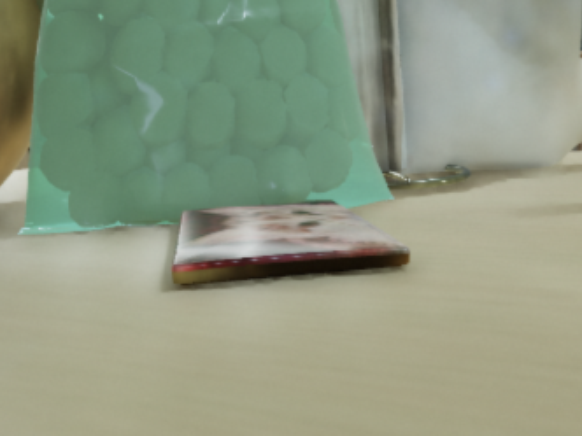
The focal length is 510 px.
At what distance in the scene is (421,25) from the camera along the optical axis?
14.30 inches

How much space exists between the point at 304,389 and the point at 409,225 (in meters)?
0.14

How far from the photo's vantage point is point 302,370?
0.342 ft

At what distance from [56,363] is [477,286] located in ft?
0.36

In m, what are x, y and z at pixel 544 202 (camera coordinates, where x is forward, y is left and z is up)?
(0.263, -0.127, 0.009)

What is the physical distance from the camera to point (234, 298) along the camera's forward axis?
14.5 centimetres

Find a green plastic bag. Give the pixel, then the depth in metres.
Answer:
(174, 97), 0.231 metres

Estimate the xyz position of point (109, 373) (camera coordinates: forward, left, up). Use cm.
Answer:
(10.5, 3.7, -3.1)

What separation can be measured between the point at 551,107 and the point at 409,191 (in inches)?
5.53

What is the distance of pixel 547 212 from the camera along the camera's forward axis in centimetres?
23.9

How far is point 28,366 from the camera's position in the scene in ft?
0.36

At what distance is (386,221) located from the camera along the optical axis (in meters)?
0.23

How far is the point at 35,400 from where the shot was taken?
0.315 ft

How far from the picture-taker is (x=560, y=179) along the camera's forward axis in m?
0.34
